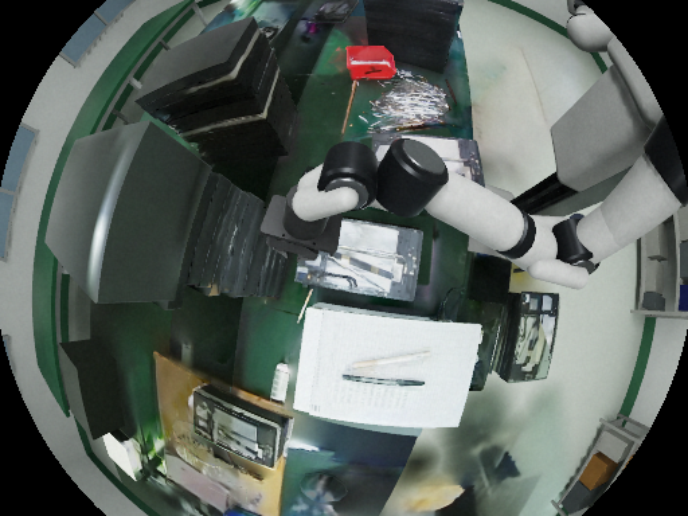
excess range of the spot at (491, 458) relative to the white paper sheet at pixel (440, 372) (millimeters) = 661
the spot at (212, 476) distance from lens (millimeters) = 491
the spot at (294, 368) depth value (millimeters) = 520
the spot at (294, 368) ↔ the white paper sheet at pixel (440, 372) distance (millimeters) = 327
